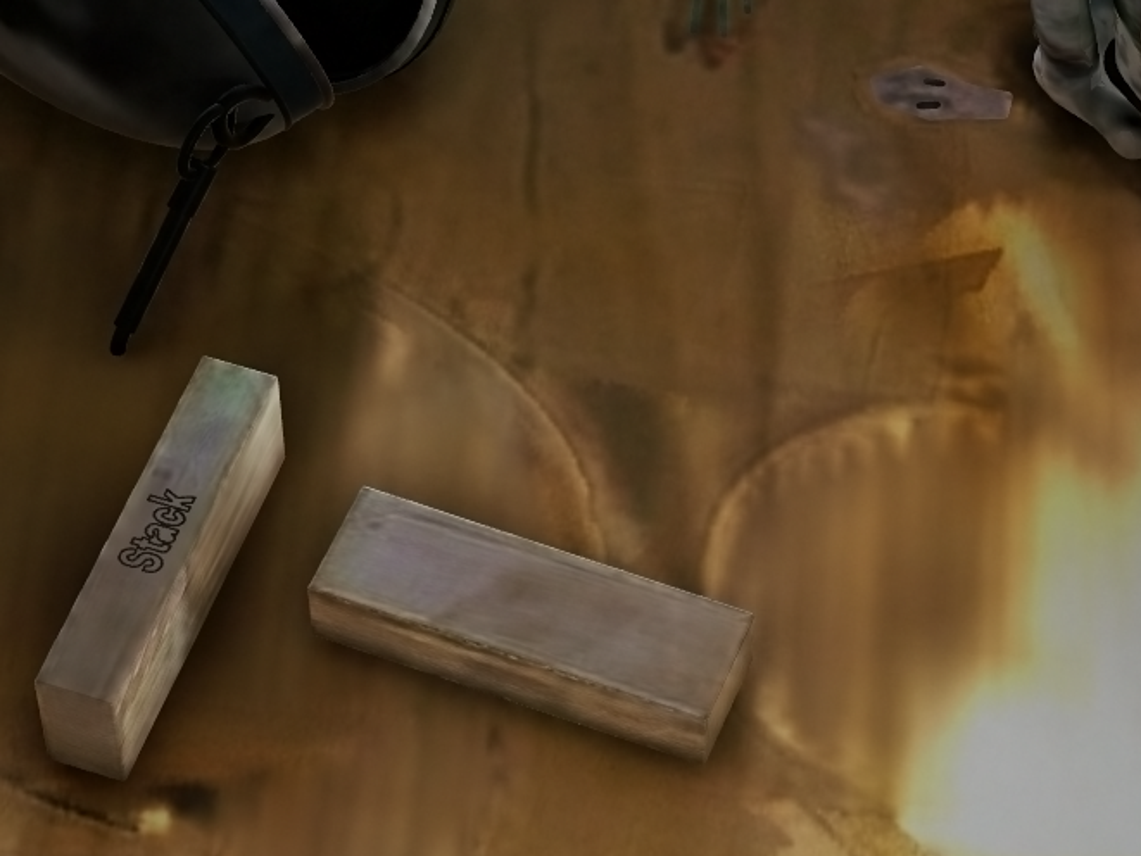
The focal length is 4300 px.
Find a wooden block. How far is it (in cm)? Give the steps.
Position in the image: (625, 629)
Endpoints: (326, 555), (736, 692)
Span in pixels = sqrt((736 - 326)^2 + (692 - 555)^2) = 432 px
Actual span ≈ 7.7 cm
Distance = focal length * actual span / span in pixels = 4300 * 7.7 / 432 = 76.6 cm
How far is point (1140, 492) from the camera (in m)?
0.789
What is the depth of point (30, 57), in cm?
81.4
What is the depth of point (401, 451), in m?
0.792
